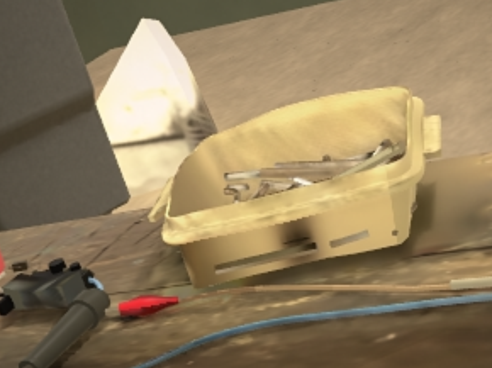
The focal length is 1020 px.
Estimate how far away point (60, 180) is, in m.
1.062
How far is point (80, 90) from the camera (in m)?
1.050
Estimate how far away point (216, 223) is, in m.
0.589
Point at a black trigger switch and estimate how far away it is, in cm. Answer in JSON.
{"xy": [46, 289], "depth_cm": 64.2}
